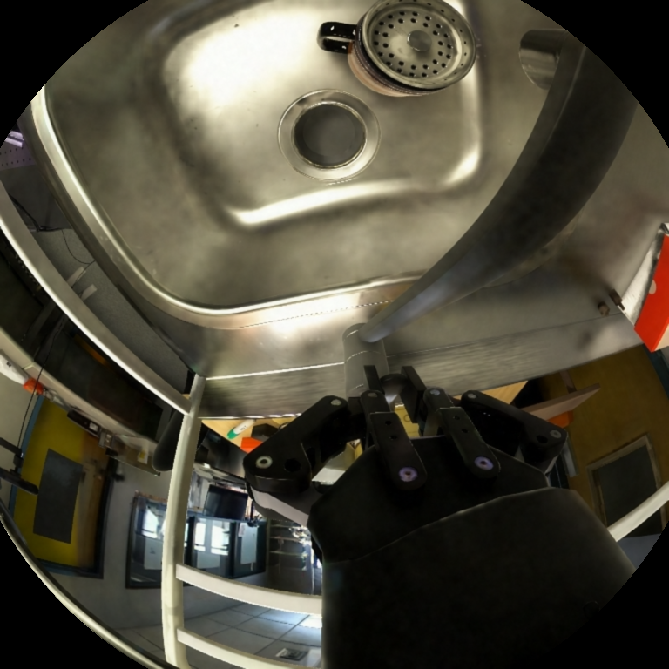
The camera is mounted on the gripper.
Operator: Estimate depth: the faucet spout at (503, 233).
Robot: 5.8 cm
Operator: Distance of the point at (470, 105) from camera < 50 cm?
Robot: Yep
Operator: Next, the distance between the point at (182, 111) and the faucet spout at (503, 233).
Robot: 35.5 cm
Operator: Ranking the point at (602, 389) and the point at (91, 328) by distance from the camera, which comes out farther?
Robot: The point at (602, 389)
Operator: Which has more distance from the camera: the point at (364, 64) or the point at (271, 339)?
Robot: The point at (271, 339)
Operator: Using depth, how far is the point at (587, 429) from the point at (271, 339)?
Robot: 144.7 cm
